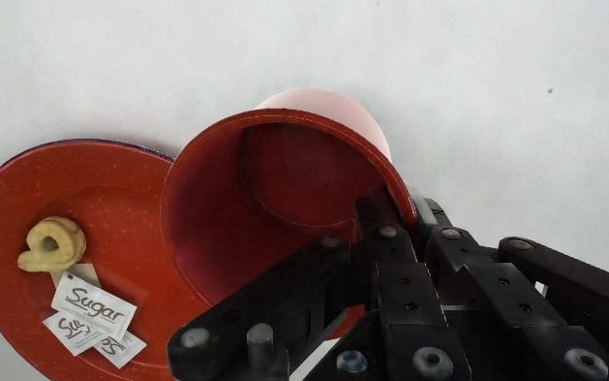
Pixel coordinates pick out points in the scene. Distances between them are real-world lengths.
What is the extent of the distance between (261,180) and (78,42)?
0.155 meters

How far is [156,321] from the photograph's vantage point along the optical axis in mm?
350

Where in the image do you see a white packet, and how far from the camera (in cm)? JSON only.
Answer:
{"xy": [82, 339], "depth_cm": 35.4}

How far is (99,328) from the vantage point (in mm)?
344

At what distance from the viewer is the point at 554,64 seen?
235 mm

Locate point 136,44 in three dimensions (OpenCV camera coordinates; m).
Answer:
(-0.105, -0.091, 0.262)

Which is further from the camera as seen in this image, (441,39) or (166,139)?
(166,139)

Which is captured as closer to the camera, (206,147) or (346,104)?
(206,147)

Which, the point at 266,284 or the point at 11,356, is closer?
the point at 266,284

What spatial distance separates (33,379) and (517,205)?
457 mm

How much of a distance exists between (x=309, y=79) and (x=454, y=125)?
0.093m

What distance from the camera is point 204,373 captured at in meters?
0.081

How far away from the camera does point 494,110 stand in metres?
0.249

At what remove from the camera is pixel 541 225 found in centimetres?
27.4

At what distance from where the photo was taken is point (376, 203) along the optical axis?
15.0cm

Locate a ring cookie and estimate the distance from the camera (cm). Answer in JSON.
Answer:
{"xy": [49, 247], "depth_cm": 32.2}

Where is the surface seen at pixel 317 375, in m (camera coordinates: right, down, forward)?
(0.002, 0.034, 0.078)

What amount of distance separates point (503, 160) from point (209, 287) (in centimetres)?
19.6

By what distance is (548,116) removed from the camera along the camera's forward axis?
247 millimetres
